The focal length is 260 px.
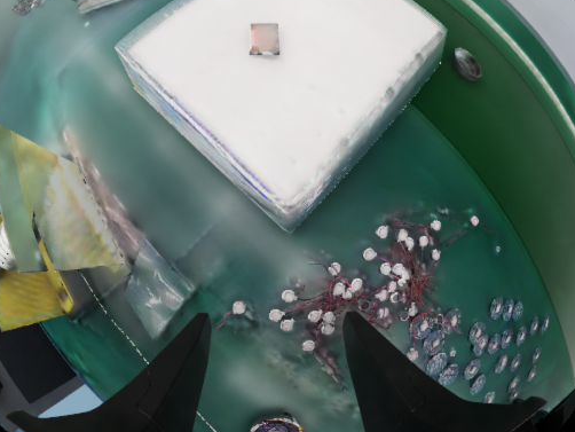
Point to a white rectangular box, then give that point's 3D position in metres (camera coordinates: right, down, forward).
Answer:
[217, 91], at (-0.038, -0.069, 0.126)

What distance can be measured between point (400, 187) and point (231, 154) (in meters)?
0.118

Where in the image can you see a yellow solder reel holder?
[20, 292]

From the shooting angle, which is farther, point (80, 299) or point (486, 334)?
point (486, 334)

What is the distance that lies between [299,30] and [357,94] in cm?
6.0

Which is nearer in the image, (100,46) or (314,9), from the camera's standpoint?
(314,9)

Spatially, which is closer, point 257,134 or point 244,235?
point 257,134

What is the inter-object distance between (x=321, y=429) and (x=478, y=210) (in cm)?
21.1

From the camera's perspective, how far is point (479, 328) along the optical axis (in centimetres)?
16.0

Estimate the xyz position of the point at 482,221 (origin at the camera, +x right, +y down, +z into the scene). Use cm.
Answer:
(16.6, 0.7, 17.3)

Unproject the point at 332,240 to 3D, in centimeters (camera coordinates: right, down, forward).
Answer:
(2.9, 1.5, 16.0)

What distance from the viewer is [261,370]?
147mm

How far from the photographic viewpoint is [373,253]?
15.6 cm

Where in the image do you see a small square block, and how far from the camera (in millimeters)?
(259, 36), 128 millimeters

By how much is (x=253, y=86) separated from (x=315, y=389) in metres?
0.195

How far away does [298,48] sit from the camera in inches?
5.24

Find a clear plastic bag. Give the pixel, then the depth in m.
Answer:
(159,282), 0.143 m

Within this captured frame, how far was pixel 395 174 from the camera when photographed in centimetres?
17.0

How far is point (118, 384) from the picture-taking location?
0.134m

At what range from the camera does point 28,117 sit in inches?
5.81

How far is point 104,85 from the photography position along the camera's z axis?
15.9 cm
